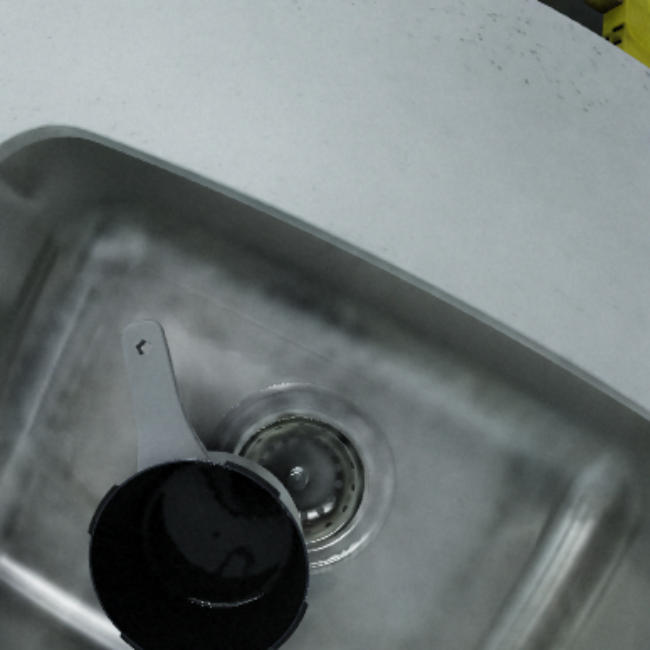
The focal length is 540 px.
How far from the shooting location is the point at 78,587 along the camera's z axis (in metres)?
0.304

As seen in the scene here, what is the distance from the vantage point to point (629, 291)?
0.623ft

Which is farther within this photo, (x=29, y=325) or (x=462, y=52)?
(x=29, y=325)

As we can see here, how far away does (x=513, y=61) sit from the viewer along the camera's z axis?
0.201 meters

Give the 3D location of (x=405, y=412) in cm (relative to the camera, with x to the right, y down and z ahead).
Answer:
(5.0, 5.3, 32.9)

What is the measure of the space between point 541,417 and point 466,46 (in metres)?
0.220

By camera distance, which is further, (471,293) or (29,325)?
(29,325)

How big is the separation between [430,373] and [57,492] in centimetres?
25.3

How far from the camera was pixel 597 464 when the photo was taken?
1.044ft

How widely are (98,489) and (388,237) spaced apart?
25.0 centimetres

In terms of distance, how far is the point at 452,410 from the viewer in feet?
1.080

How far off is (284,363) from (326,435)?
2.37 inches

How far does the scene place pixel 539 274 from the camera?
18.9cm

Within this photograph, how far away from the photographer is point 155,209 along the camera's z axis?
0.311 m

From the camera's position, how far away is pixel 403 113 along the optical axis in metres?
0.195

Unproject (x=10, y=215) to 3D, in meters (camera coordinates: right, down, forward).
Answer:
(-0.158, -0.059, 0.241)

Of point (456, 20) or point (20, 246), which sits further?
point (20, 246)
